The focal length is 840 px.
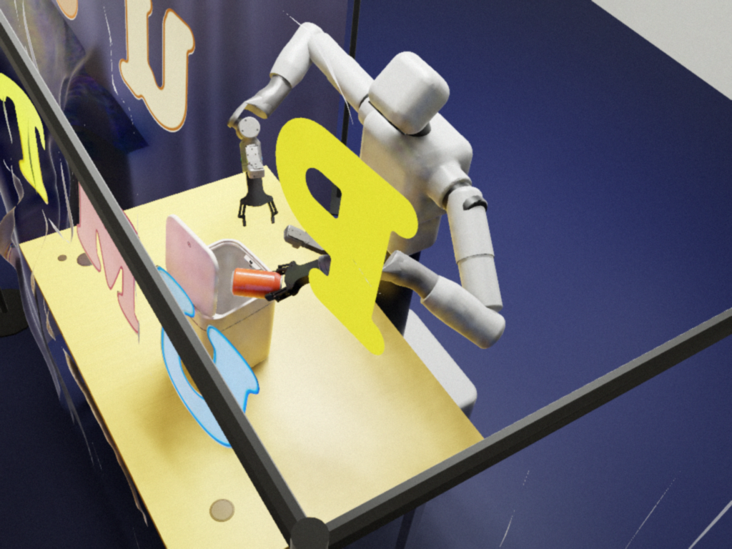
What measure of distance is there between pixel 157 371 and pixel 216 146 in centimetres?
119.3

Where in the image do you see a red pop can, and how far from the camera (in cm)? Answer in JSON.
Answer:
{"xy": [249, 279], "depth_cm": 193.4}

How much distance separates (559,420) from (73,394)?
8.828 ft

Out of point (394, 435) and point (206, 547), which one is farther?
point (394, 435)

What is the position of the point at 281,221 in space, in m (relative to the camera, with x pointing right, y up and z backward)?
(-0.266, 0.165, -2.636)

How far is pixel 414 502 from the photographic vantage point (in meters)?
0.553

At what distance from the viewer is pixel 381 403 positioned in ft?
7.243

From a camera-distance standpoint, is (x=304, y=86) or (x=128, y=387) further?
(x=304, y=86)

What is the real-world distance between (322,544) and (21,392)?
2761 millimetres

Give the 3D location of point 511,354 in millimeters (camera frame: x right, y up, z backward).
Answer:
(575, -318, -3314)

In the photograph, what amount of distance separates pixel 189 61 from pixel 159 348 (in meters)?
1.077

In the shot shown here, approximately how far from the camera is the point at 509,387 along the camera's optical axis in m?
3.204

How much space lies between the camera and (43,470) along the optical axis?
9.160 ft

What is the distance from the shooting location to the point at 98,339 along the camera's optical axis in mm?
2261

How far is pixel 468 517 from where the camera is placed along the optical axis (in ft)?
9.257

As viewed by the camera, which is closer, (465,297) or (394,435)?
(465,297)

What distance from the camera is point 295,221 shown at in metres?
2.642

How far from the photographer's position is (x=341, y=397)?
2.209m
